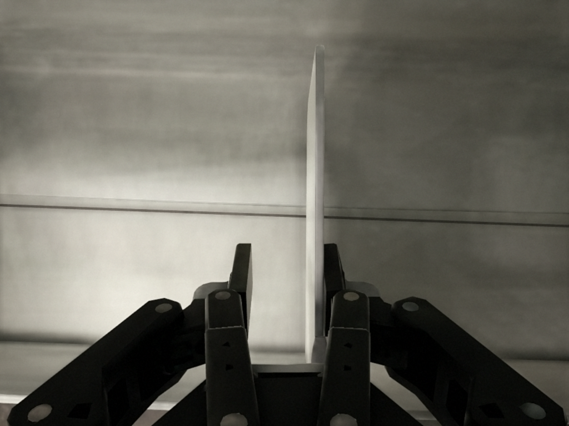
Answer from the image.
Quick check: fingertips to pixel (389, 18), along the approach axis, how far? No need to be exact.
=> Approx. 3in.
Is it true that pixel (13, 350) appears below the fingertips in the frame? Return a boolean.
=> True.
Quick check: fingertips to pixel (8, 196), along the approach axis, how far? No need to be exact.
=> Approx. 3in.
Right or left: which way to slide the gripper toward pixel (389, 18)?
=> Right.
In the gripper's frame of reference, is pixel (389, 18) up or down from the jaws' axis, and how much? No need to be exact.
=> Up by 4in.
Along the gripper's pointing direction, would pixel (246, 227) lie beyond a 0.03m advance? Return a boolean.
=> True
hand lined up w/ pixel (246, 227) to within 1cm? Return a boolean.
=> False
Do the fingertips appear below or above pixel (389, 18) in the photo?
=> Below.
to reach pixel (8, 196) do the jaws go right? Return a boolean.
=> False
